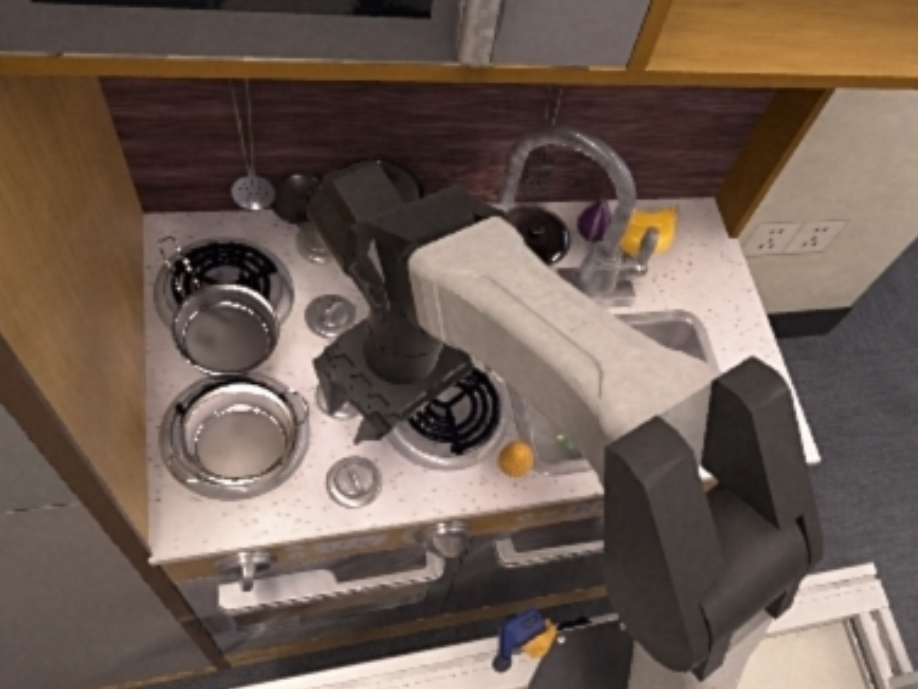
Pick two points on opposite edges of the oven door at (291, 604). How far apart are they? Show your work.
Real span ≈ 29.2 cm
Edge pixels: (199, 619), (452, 579)
Span in the image = sqrt((452 - 199)^2 + (619 - 579)^2) = 256 px
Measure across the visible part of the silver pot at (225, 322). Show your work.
Real span ≈ 7.9 cm
Edge pixels: (179, 352), (223, 285)
Span in the image = sqrt((223 - 179)^2 + (352 - 285)^2) = 80 px
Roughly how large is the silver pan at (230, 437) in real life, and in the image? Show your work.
Real span ≈ 9.6 cm
Edge pixels: (180, 430), (294, 441)
Span in the image = sqrt((294 - 180)^2 + (441 - 430)^2) = 115 px
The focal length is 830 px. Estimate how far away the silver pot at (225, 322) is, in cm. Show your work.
Depth = focal length * real span / span in the image = 830 * 7.9 / 80 = 82.0 cm
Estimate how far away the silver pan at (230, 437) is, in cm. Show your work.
Depth = focal length * real span / span in the image = 830 * 9.6 / 115 = 69.3 cm
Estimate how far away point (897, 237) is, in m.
1.470
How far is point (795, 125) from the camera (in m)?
0.887
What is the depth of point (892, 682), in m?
0.807
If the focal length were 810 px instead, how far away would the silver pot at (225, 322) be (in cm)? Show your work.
Depth = focal length * real span / span in the image = 810 * 7.9 / 80 = 80.0 cm
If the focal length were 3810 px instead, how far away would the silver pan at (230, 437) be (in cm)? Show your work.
Depth = focal length * real span / span in the image = 3810 * 9.6 / 115 = 318.1 cm
